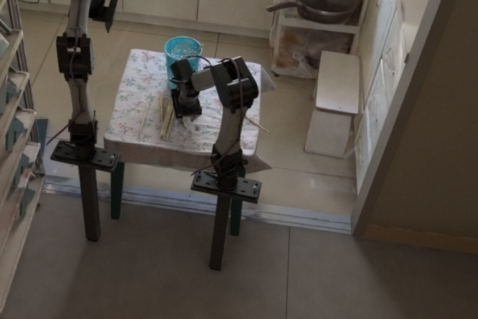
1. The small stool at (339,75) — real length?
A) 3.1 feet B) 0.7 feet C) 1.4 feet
C) 1.4 feet
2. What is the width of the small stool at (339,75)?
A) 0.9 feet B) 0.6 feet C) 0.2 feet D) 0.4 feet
B) 0.6 feet
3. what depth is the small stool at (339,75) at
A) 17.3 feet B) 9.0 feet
B) 9.0 feet
